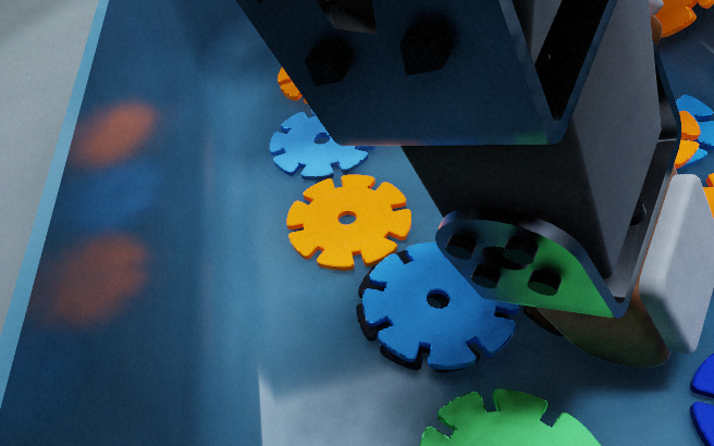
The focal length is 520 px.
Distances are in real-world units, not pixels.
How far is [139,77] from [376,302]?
0.073 metres

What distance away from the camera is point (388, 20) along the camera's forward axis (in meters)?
0.046

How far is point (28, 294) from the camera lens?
5.5 cm

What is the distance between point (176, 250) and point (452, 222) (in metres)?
0.062

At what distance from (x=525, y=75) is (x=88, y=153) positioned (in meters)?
0.064

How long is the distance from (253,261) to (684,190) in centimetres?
8.8

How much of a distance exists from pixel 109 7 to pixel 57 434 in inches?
3.43

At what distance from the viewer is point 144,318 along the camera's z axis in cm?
8.5

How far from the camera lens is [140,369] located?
0.259 ft

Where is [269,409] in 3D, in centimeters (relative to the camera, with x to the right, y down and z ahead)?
(-2.0, 4.0, 10.8)

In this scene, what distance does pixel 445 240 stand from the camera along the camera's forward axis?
0.271 feet

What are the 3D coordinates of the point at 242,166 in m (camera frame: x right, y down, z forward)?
(-0.037, -0.017, 0.159)

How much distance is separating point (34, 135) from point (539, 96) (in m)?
0.198

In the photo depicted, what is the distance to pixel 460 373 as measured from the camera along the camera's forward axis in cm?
11.3

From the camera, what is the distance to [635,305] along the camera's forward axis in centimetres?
9.0

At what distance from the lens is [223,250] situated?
134mm

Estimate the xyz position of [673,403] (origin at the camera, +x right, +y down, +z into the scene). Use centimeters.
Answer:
(5.5, 3.4, 10.8)

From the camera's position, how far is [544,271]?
0.078 m
